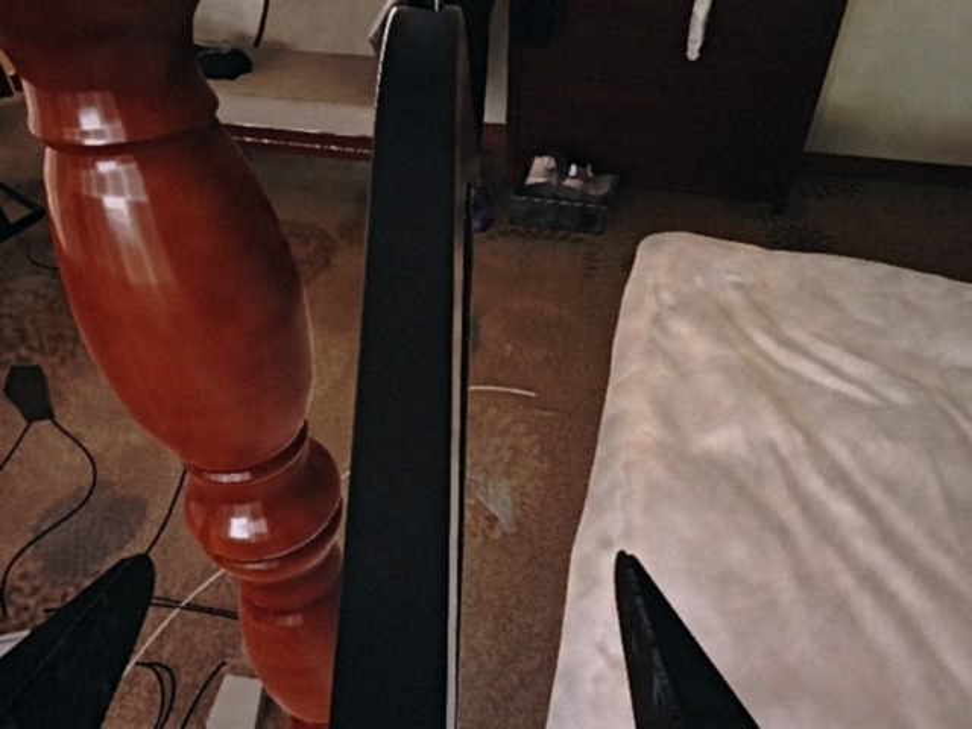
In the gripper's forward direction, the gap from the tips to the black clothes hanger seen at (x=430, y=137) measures 0.05 meters.
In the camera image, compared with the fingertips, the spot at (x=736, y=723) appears lower.
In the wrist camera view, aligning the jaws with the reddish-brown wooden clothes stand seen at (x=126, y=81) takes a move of 0.08 meters left and 0.04 meters up.
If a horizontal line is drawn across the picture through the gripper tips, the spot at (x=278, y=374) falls above it.
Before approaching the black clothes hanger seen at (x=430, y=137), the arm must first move 0.00 meters right and 0.04 meters up.
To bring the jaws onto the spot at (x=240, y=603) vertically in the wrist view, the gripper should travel 0.22 meters down.
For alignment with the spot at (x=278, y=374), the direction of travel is left.
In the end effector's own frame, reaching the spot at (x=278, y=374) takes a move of 0.06 meters left, 0.06 meters down and 0.14 meters forward.
